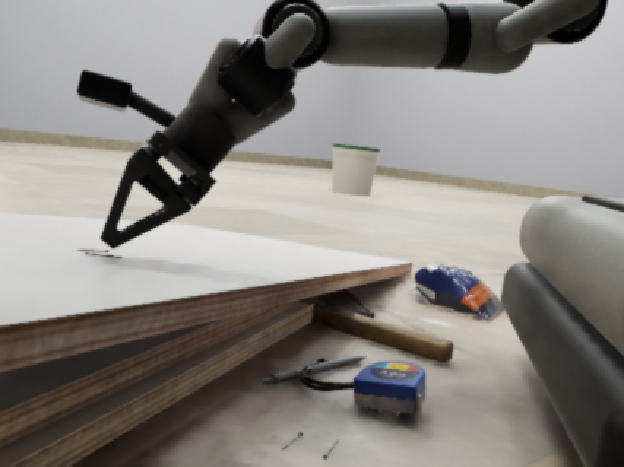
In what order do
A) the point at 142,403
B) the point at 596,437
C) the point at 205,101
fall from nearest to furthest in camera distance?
the point at 596,437 → the point at 142,403 → the point at 205,101

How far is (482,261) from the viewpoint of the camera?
1501 millimetres

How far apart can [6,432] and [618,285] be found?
35.3 cm

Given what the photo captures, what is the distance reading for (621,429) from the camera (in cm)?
31.9

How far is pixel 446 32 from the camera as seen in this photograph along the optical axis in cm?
60.3

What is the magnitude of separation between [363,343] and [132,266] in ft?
1.07

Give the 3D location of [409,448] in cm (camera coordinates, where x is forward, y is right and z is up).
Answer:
(49.3, 7.7, -16.9)

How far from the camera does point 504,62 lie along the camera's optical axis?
62.9 cm

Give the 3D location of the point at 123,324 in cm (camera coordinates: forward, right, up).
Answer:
(34.9, -10.4, -5.0)

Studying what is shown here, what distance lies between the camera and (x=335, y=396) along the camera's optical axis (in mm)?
582

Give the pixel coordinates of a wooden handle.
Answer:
(411,342)

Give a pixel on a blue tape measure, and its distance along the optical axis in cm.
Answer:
[393,391], 53.6 cm

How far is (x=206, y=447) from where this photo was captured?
46.1cm

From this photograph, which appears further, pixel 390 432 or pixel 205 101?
pixel 205 101

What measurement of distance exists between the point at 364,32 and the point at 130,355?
353 millimetres

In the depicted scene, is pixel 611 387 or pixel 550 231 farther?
pixel 550 231

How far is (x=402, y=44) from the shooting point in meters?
0.60

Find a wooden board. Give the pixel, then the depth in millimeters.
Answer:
(104,419), 400 millimeters

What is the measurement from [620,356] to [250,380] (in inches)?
13.07

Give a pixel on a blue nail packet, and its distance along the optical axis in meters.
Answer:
(452, 283), 0.968 meters

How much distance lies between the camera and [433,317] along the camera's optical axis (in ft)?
3.00
